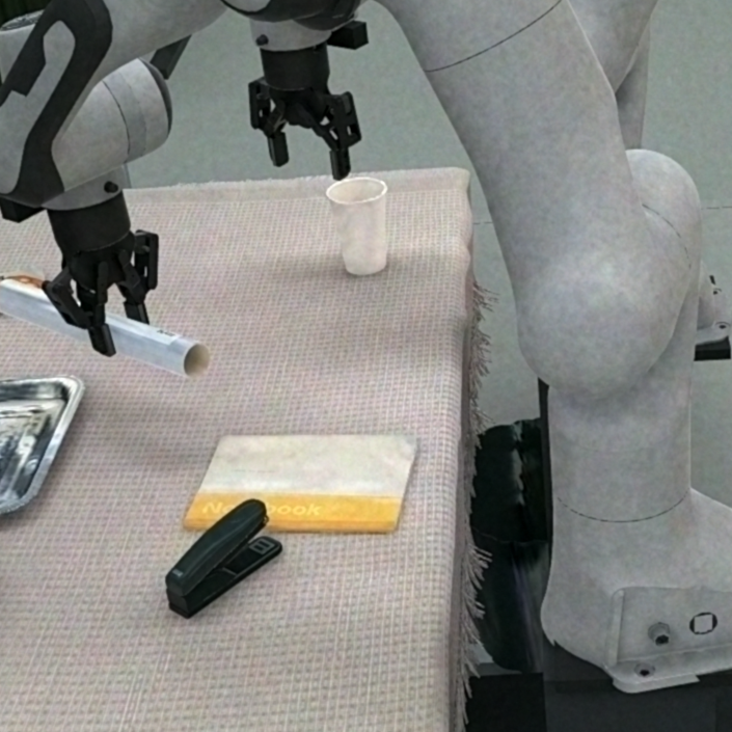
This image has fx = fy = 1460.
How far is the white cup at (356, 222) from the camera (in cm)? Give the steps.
True size ≈ 12.0 cm
Endpoints: (356, 177), (356, 274)
Size in the image = 274 - 177 = 97 px
Distance from the camera = focal length · true size / size in the image = 1460 · 12.0 / 97 = 180.6 cm
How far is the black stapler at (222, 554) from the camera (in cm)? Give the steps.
True size ≈ 11.1 cm
Endpoints: (167, 595), (267, 523)
Size in the image = √((267 - 167)² + (595 - 523)²) = 123 px
Distance from the camera = focal length · true size / size in the image = 1460 · 11.1 / 123 = 131.8 cm
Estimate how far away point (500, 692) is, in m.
1.969
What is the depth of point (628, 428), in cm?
108.5
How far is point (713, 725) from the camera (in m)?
1.213
